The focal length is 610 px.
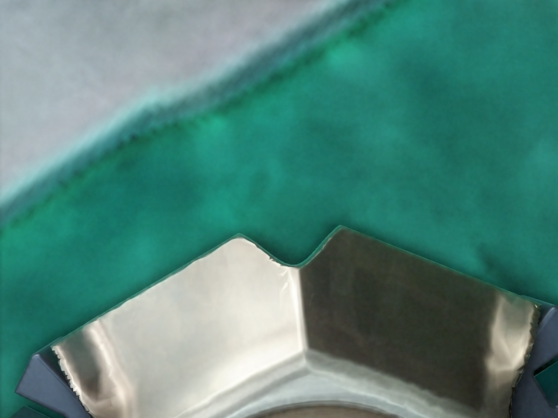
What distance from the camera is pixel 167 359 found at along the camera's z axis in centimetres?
8.0

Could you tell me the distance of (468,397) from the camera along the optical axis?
7.7 cm

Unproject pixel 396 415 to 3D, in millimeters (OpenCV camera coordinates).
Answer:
(14, 25, 76)

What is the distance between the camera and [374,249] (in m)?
0.087

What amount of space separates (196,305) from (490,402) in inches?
1.57

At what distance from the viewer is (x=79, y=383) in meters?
0.079

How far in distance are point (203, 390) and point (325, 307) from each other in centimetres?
1.9

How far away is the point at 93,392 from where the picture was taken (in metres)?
0.078

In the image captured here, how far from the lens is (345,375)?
75 mm

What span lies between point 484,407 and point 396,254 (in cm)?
2.3

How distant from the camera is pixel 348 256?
8.5 cm

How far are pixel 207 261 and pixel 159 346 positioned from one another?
13 mm

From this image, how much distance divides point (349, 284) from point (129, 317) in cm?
3.1

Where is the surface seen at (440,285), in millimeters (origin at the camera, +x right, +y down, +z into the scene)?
(23, 11, 86)

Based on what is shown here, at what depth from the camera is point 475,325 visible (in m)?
0.084

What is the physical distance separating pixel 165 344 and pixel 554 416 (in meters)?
0.054

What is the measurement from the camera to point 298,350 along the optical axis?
76mm

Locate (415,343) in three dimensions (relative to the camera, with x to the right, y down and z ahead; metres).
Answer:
(0.018, 0.017, 0.080)
